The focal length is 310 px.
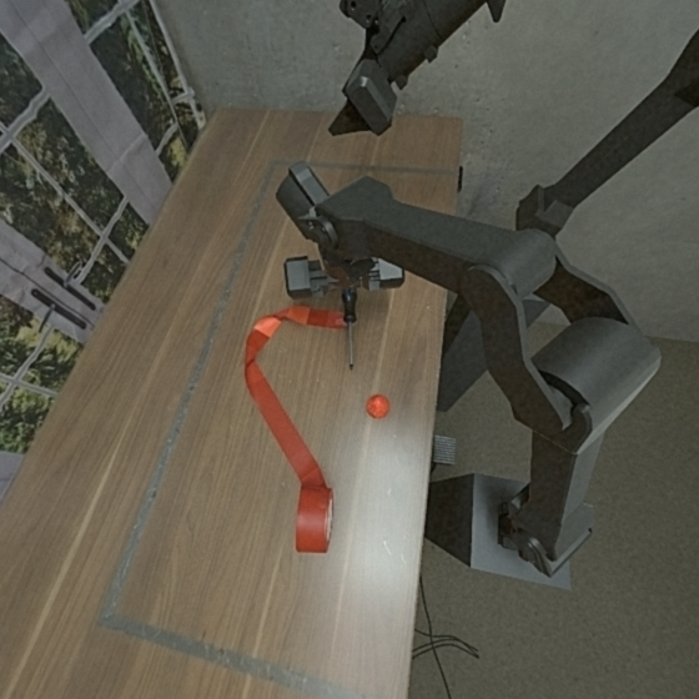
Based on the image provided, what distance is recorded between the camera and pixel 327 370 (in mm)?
597

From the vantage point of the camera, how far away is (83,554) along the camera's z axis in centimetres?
46.0

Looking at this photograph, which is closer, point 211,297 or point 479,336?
point 211,297

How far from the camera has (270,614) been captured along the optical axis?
1.370ft

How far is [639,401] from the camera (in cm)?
141.2

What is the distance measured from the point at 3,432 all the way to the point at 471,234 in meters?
0.78

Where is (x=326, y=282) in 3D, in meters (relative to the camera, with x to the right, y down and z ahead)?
(-0.041, -0.097, 0.503)

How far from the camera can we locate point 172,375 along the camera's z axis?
604 mm

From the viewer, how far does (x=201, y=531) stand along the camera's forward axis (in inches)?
18.59

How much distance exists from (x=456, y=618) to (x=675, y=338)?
1.62 metres

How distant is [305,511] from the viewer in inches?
16.00

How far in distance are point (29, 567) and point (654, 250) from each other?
1.87 metres

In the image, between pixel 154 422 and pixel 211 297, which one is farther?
pixel 211 297

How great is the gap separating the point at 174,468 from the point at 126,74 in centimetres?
82.4

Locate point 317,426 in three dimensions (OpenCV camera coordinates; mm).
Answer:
(-62, 149, 547)

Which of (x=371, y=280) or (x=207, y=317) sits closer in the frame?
(x=371, y=280)

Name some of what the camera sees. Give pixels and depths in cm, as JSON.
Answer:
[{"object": "red ribbon", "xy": [308, 531], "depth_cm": 39.6}]

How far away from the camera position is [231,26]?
2.778ft
